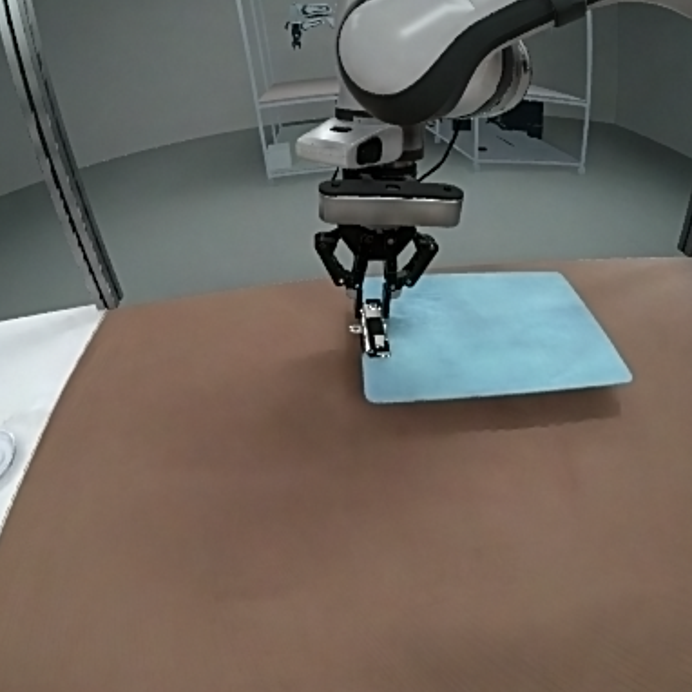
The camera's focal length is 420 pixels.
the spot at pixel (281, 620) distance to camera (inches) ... 10.8
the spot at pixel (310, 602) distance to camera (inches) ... 11.3
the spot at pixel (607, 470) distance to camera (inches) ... 14.3
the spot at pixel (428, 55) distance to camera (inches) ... 7.7
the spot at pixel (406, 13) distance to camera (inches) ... 7.3
